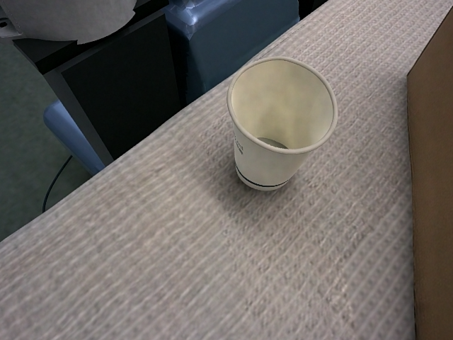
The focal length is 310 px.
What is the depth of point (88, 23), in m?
0.314
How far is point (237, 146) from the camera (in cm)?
22.3
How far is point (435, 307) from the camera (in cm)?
19.7
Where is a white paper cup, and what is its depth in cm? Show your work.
Pixel: (282, 96)
Endpoints: (275, 56), (292, 176)
Span in the image = sqrt((292 - 275)^2 + (176 - 56)^2) = 121 px
Physical span: about 8.6 cm
Distance from the camera = focal length * physical span / span in the image = 310 * 8.6 / 121 = 22.0 cm
